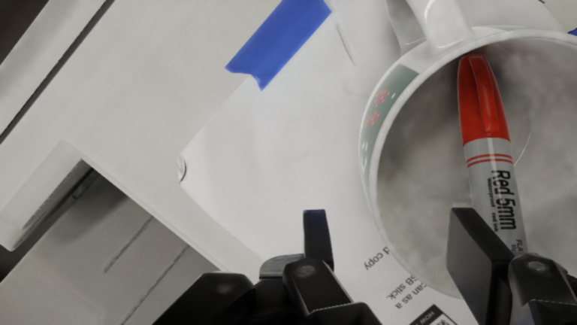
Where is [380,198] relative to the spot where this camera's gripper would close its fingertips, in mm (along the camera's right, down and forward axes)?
(17, -5, 103)

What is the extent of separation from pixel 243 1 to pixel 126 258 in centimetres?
22.6

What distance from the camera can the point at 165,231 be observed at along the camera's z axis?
16.23 inches

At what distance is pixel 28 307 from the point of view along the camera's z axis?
0.397 m

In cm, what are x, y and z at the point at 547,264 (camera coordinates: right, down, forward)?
(6.1, 2.4, 12.4)

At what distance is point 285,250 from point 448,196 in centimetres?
10.4

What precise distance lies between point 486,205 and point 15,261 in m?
1.491

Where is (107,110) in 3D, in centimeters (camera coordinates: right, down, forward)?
(-10.4, -3.0, 30.0)

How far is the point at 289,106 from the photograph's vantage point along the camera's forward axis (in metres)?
0.299

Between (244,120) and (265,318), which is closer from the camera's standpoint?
(265,318)

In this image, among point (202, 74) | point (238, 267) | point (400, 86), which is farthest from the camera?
point (238, 267)

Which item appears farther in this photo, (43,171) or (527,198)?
(43,171)

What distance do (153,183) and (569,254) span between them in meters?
0.225

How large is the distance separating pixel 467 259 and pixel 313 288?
0.188 ft

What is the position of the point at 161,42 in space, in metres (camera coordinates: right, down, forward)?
(-0.070, -0.066, 0.288)

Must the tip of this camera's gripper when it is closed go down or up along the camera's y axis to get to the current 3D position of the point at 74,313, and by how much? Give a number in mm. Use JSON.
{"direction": "down", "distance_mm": 92}

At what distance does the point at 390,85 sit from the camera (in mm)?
228

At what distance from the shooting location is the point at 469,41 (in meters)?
0.201

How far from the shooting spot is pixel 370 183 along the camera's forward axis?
0.217m

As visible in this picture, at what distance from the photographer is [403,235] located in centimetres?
25.9

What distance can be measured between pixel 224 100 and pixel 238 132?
0.066 ft

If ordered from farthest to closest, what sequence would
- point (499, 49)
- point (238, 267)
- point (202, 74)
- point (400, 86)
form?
point (238, 267) → point (202, 74) → point (499, 49) → point (400, 86)

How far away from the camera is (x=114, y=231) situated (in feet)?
1.320

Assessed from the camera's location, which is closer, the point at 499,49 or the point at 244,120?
the point at 499,49

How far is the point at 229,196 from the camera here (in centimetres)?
31.6

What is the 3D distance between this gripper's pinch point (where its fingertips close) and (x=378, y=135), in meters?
0.054

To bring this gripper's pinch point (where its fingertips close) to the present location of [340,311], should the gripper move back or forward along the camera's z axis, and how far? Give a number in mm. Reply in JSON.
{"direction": "back", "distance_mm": 72}
